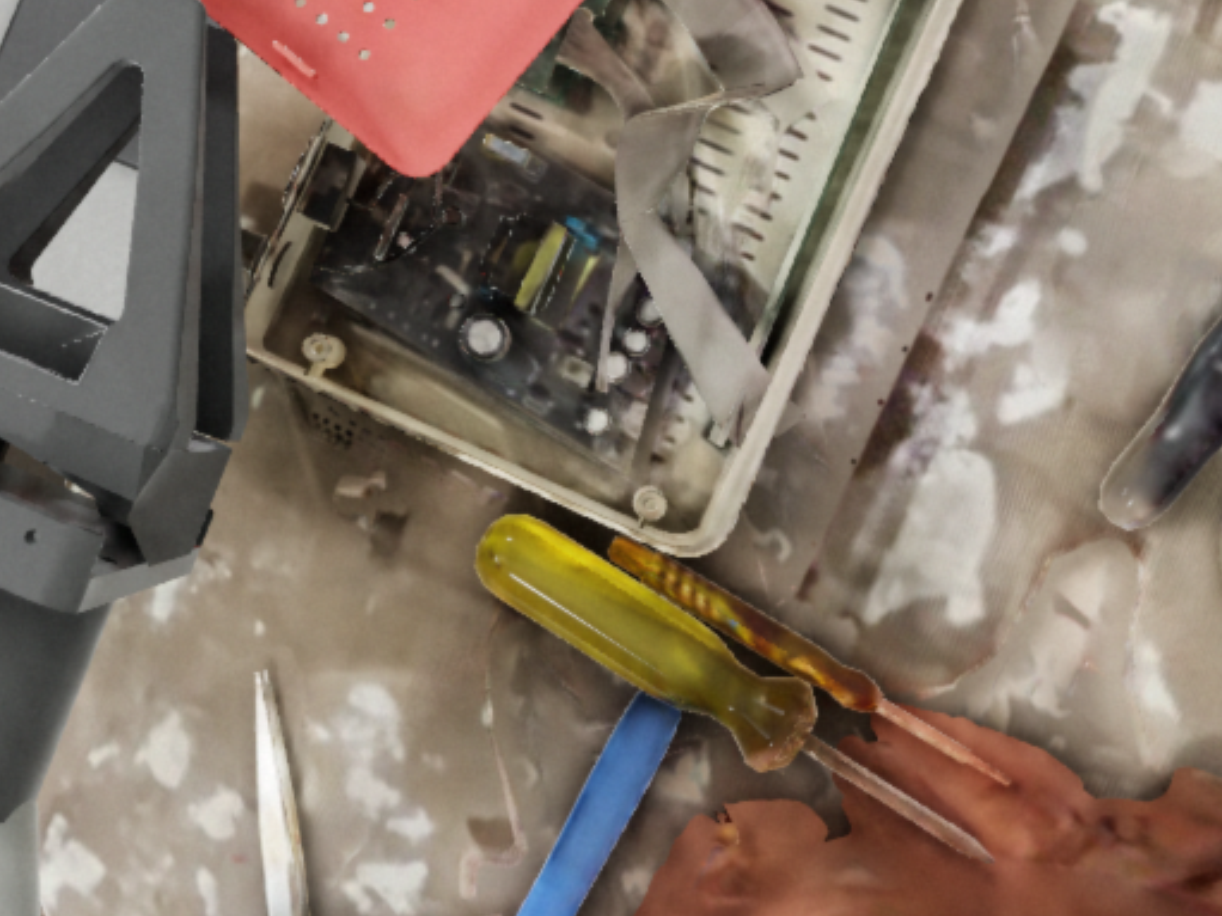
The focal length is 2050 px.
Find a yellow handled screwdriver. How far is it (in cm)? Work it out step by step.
Location: (539, 577)
Edges: (488, 531), (986, 863)
Size in pixels = √((986 - 488)² + (863 - 531)²) = 599 px
Physical size ≈ 16.5 cm
Distance from the camera = focal length · physical size / size in pixels = 2050 · 16.5 / 599 = 56.5 cm
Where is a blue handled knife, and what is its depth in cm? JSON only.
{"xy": [584, 828], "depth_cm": 58.4}
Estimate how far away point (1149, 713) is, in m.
0.585
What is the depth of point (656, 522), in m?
0.599
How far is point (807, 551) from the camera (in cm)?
59.8
